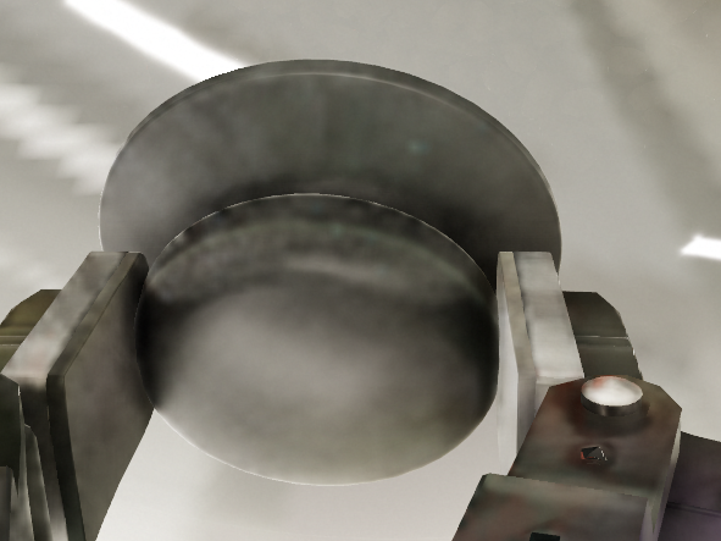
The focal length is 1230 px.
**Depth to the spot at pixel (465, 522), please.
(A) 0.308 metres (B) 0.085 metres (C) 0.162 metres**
(B) 0.085 metres

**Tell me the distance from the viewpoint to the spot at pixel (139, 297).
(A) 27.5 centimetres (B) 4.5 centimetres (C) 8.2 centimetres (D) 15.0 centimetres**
(D) 15.0 centimetres

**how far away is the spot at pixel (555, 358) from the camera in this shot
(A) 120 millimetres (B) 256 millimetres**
(A) 120 millimetres

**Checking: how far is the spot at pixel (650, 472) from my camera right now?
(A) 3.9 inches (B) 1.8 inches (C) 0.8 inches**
(A) 3.9 inches

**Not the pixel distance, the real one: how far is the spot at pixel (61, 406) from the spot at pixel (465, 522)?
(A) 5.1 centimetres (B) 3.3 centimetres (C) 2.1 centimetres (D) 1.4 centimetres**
(A) 5.1 centimetres

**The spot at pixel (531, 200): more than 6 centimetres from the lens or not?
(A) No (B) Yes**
(B) Yes

